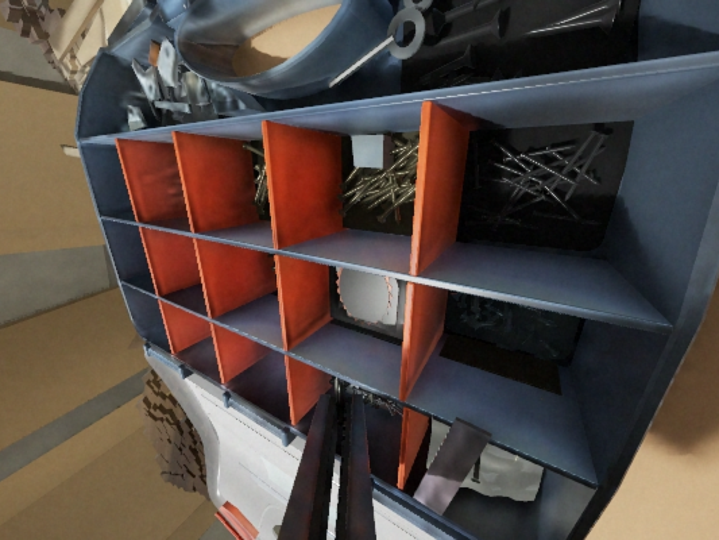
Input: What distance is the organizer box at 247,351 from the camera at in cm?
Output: about 17.9 cm
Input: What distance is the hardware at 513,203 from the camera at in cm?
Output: about 10.5 cm
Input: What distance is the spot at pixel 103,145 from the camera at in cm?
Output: about 18.5 cm
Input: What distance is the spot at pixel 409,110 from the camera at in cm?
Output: about 7.6 cm
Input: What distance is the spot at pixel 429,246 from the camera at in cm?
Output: about 8.8 cm
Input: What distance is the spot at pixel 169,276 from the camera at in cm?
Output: about 18.4 cm
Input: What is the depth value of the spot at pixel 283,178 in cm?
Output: about 10.5 cm
